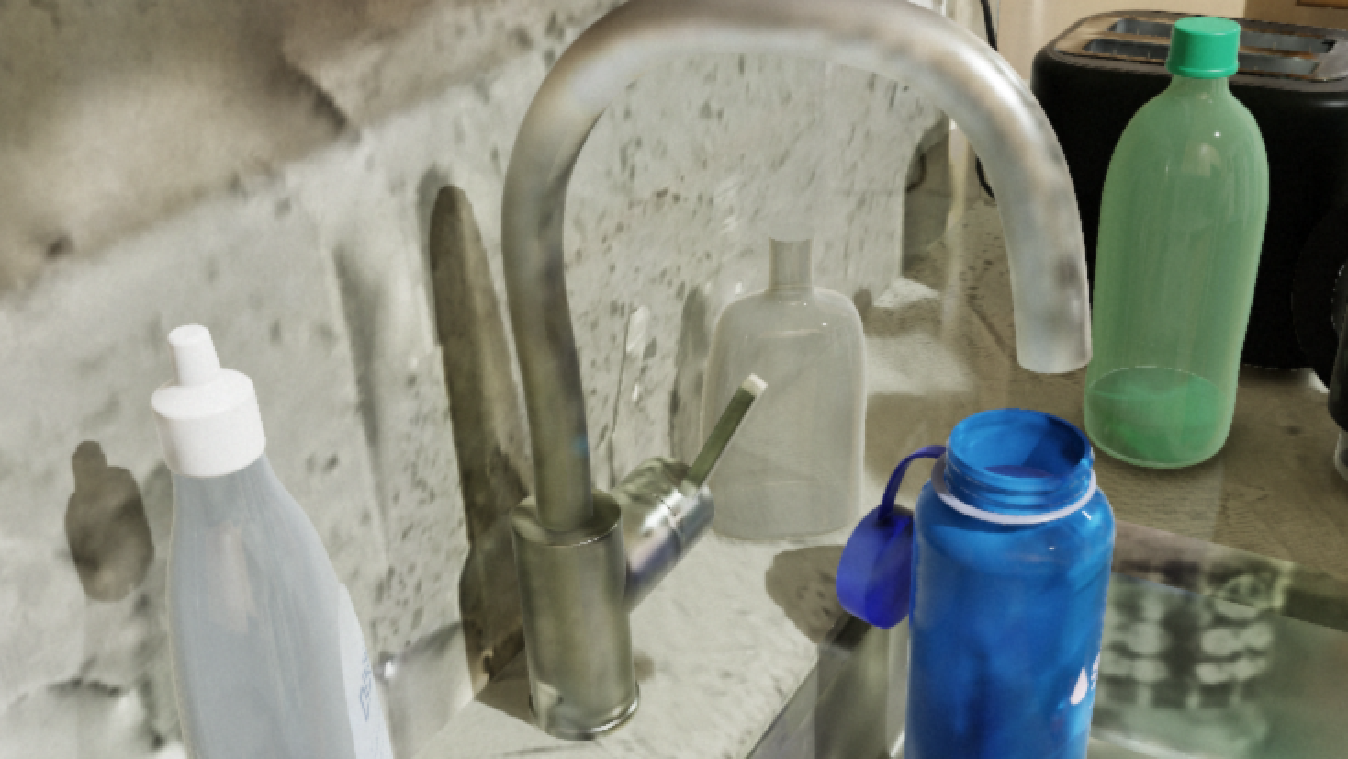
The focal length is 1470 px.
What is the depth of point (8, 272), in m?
0.45
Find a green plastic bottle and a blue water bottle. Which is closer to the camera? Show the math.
Green plastic bottle: at (1194, 254), depth ≈ 79.6 cm
Blue water bottle: at (1016, 745), depth ≈ 69.9 cm
Compare the depths: 69.9 < 79.6
Answer: blue water bottle
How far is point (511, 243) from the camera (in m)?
0.59
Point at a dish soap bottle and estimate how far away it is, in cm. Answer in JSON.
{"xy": [314, 725], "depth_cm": 46.2}
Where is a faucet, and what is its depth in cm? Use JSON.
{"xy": [568, 633], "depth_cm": 66.3}
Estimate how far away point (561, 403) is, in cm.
61.9
